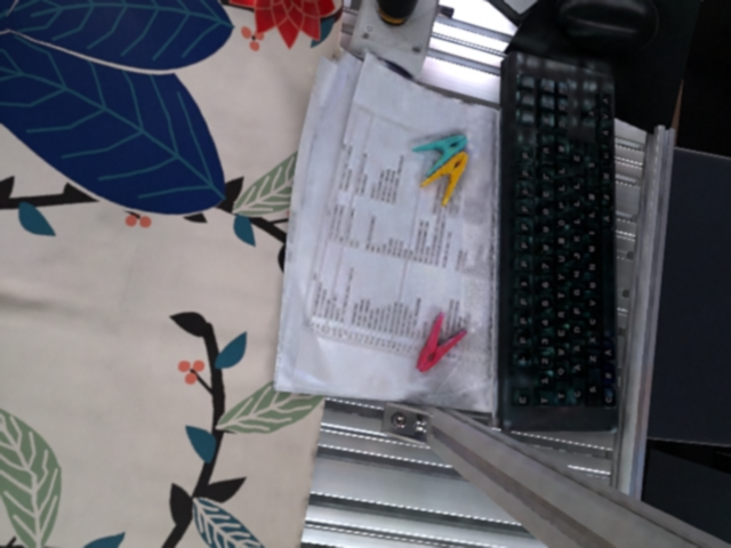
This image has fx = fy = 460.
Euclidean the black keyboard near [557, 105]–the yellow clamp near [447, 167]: 13.3 cm.
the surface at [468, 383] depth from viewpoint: 42.3 cm.
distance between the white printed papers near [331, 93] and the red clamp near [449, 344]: 24.7 cm.
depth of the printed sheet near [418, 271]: 42.9 cm.
